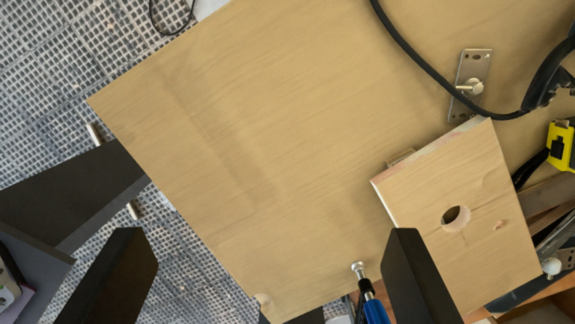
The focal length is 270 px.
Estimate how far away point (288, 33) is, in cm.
28.3
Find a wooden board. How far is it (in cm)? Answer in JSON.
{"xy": [481, 241], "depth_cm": 34.6}
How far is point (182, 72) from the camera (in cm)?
29.4
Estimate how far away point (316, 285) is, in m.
0.401
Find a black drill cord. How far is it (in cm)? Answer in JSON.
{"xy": [451, 91], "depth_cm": 28.8}
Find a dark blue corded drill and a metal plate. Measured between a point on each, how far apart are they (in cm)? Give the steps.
Dark blue corded drill: at (544, 86), depth ~ 26.5 cm
Metal plate: at (465, 79), depth ~ 30.1 cm
Difference in the image plane ~ 5.7 cm
Depth difference = 30.1 - 26.5 = 3.6 cm
Distance = sqrt(difference in the image plane**2 + depth difference**2) = sqrt(5.7**2 + 3.6**2) = 6.7 cm
